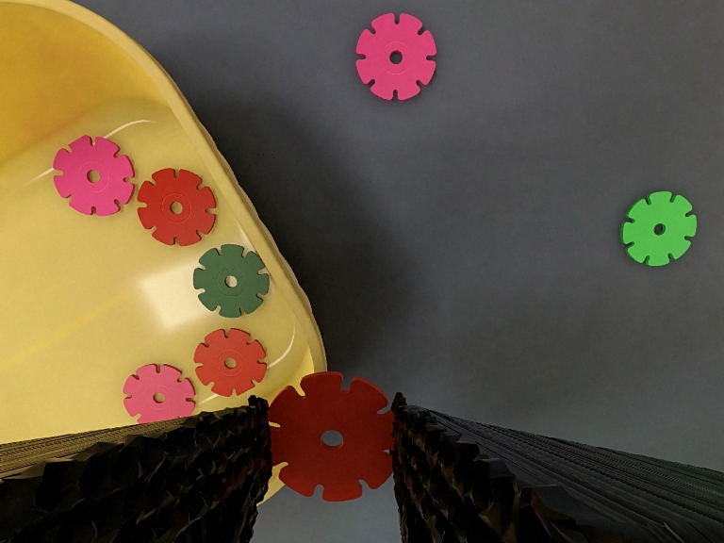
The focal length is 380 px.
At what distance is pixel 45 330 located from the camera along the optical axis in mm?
171

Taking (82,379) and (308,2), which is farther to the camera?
(82,379)

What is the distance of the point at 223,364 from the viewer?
6.83 inches

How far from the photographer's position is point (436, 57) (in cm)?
15.7

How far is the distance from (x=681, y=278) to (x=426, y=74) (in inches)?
5.94

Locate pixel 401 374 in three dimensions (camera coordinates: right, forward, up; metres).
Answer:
(0.019, 0.182, -0.050)

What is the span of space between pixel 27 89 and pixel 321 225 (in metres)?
0.111

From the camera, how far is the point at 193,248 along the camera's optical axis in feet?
0.545

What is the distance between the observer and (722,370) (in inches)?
7.28

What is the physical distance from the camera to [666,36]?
15.8 centimetres

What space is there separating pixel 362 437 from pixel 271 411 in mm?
22

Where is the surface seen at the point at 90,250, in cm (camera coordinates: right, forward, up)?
(-11.9, 16.5, 0.9)

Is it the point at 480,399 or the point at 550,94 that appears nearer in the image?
the point at 550,94

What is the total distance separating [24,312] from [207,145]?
5.57 inches

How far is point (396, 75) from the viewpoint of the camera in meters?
0.156

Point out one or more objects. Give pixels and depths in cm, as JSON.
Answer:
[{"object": "dark green snowflake block", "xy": [204, 279], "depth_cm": 16.7}, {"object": "pink snowflake block", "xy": [97, 196], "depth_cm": 15.9}, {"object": "red snowflake block", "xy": [341, 466], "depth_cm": 8.9}]

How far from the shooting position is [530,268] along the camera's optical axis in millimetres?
174
